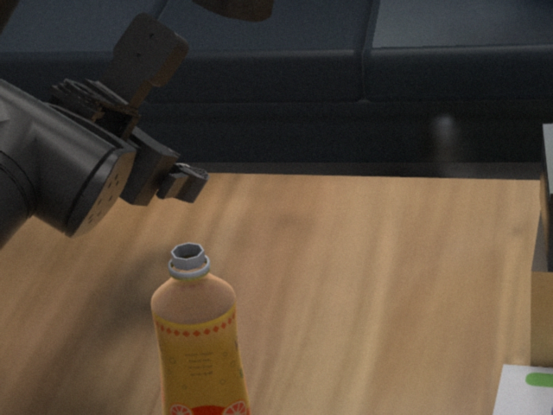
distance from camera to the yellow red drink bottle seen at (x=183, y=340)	103.7 centimeters.
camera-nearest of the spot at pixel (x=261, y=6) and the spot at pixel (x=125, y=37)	The spot at pixel (x=125, y=37).
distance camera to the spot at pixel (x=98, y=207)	101.7 centimeters.
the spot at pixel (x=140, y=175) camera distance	118.6 centimeters.
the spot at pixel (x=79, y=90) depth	109.1 centimeters.
